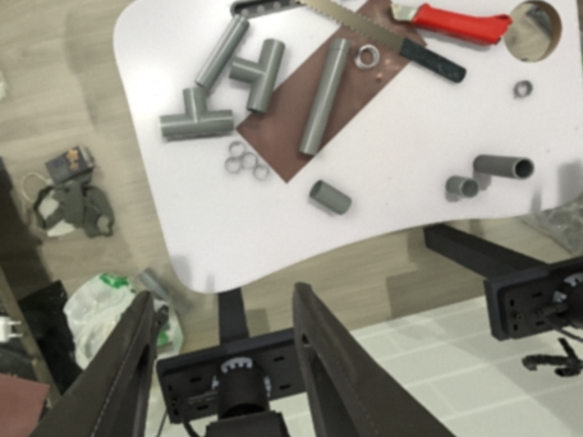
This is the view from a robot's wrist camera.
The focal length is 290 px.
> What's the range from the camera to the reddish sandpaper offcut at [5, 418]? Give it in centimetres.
37.7 cm.
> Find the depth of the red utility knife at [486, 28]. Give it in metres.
0.364 m.
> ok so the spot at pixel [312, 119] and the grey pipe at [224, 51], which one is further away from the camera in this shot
The spot at pixel [312, 119].
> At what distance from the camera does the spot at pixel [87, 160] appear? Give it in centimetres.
47.3 cm.
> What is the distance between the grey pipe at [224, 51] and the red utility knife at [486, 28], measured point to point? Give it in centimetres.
31.5 cm.
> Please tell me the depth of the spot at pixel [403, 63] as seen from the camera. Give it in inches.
14.3 in.
